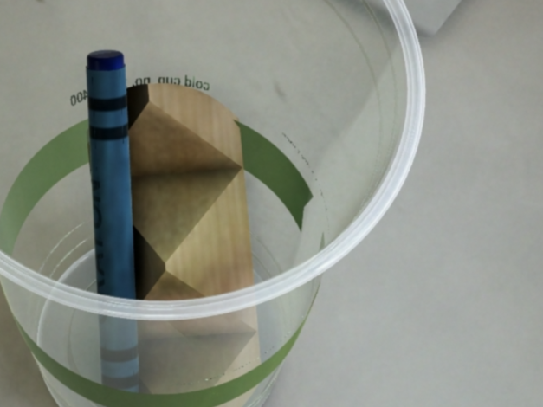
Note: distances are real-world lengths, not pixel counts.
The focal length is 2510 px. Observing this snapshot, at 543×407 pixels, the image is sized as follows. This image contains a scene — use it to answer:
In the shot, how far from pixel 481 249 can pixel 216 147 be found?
0.245 ft

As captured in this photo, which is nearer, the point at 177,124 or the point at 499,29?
the point at 177,124

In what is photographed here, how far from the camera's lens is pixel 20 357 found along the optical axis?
1.773ft

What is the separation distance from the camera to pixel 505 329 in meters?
0.55

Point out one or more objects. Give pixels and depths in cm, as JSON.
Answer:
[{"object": "blue stick", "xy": [104, 185], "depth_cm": 50.5}]

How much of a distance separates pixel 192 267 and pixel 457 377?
68 millimetres

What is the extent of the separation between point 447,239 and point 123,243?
0.277 ft

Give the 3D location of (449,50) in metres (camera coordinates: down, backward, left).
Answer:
(-0.035, -0.582, -0.041)

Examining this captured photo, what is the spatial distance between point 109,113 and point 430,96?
0.336ft

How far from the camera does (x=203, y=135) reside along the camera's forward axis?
0.51m

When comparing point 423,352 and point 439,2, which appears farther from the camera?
point 439,2

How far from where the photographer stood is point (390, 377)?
1.777 ft

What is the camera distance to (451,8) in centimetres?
58.4

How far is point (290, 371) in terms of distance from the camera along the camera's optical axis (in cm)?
54.1

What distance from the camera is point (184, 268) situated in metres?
0.51

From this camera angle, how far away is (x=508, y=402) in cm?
54.0

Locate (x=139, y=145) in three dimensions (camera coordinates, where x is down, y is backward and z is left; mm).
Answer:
(-12, -514, 27)
